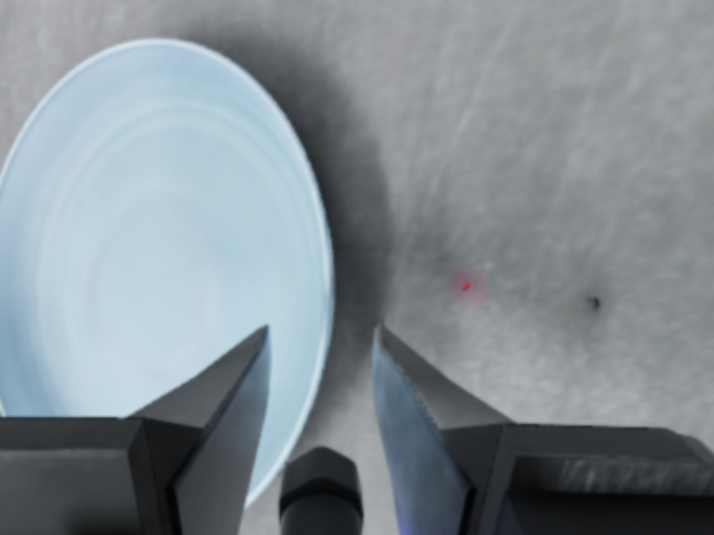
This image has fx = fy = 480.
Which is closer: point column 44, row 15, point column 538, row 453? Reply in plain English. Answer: Of point column 44, row 15 and point column 538, row 453, the one in front from the camera's view is point column 538, row 453.
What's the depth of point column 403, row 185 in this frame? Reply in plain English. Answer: Seen from the camera, point column 403, row 185 lies at a depth of 16.7 cm.
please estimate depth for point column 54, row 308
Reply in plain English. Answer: The camera sees point column 54, row 308 at a depth of 23.7 cm.
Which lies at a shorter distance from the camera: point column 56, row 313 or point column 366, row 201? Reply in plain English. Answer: Measured from the camera, the closer of point column 56, row 313 and point column 366, row 201 is point column 366, row 201.
